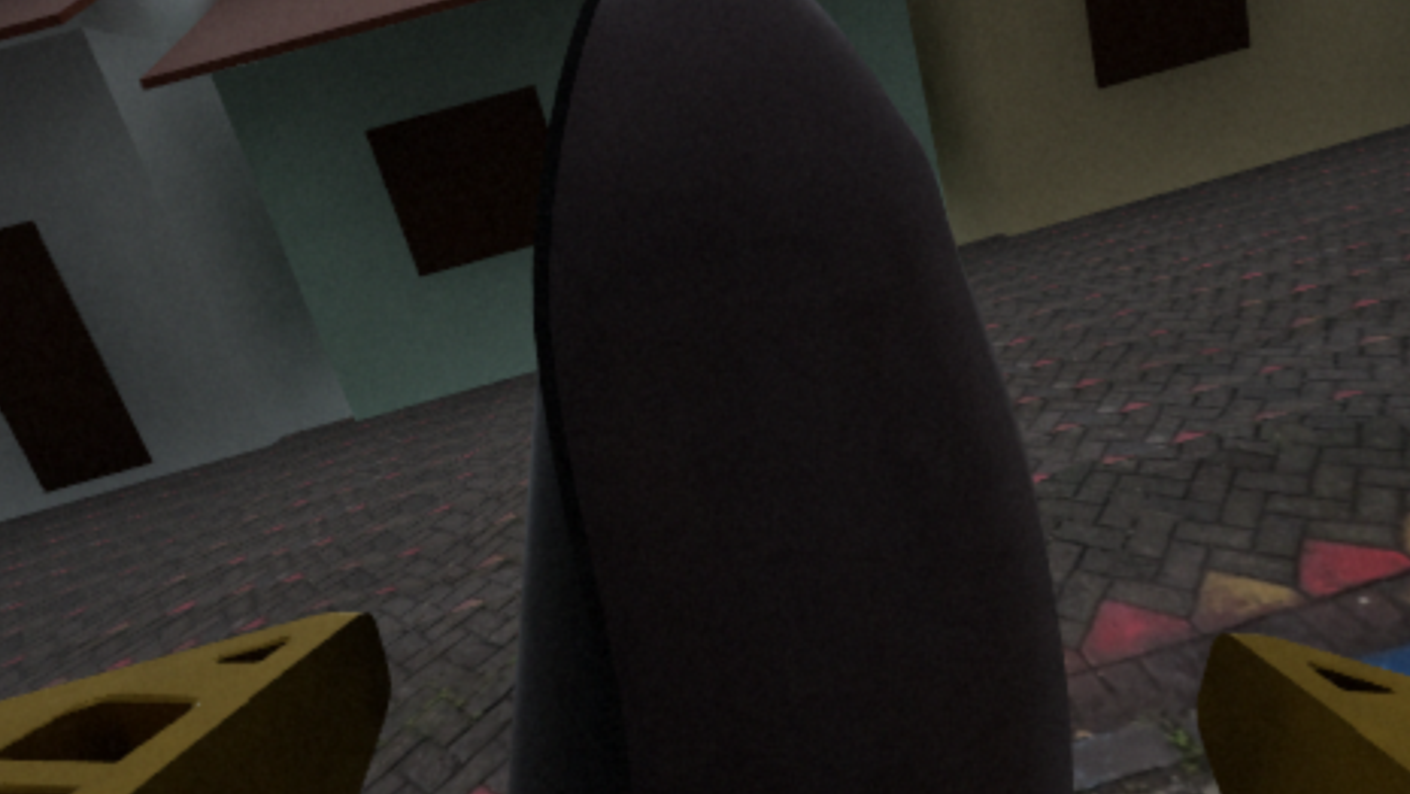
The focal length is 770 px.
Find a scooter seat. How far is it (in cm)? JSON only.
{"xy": [705, 377], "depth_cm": 7.4}
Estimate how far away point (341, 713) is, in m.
0.084
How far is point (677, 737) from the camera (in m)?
0.081
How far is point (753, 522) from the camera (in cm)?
7.7
